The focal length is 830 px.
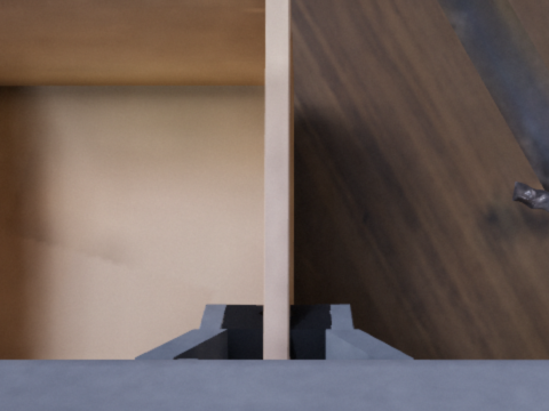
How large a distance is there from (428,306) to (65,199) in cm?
12.9

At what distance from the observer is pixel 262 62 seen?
25.6cm

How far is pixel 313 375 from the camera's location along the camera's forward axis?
14.4 centimetres

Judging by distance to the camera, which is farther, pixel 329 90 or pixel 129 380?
pixel 329 90

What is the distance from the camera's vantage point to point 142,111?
281 millimetres

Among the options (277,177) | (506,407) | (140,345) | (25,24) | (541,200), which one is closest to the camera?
(506,407)

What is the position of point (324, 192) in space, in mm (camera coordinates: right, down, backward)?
(18, -5, -298)

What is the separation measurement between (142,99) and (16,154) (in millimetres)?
45

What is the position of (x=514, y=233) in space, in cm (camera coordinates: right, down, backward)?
(8.5, 1.0, -29.3)

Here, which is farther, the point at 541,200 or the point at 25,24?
the point at 541,200

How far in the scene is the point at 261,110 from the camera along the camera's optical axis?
28.0cm

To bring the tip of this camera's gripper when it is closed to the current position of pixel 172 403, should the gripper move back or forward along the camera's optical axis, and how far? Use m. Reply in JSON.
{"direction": "back", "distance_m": 0.069}

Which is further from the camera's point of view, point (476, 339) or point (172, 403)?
point (476, 339)

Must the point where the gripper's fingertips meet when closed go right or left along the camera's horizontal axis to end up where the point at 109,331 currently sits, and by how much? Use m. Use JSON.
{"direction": "left", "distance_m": 0.054}

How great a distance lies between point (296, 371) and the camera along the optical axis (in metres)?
0.145

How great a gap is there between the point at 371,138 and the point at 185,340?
0.470 feet

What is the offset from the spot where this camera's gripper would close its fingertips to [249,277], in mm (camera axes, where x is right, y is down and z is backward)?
(-9, -7, -66)

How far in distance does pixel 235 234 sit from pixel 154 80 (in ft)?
0.188

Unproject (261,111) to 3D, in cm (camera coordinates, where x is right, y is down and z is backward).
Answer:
(-0.4, -3.2, -28.0)

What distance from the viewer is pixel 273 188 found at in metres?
0.189

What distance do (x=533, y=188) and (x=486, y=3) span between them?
0.233 ft

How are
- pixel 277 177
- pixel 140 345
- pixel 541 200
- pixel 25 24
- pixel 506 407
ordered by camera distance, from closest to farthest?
pixel 506 407 < pixel 277 177 < pixel 25 24 < pixel 140 345 < pixel 541 200

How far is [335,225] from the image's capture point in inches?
11.65

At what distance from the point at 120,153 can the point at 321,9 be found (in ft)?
0.304

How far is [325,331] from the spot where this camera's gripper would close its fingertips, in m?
0.023

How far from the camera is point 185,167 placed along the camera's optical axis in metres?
0.278

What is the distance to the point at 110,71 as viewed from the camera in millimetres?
267
